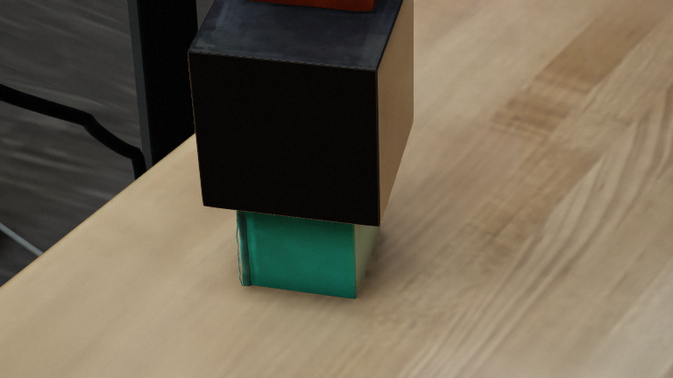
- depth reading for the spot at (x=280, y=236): 619 mm.
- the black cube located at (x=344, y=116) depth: 566 mm.
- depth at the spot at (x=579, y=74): 745 mm.
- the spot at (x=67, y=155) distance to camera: 2374 mm.
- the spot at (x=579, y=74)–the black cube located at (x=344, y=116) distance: 210 mm.
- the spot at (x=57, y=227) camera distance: 2247 mm.
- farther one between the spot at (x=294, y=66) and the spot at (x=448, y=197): The spot at (x=448, y=197).
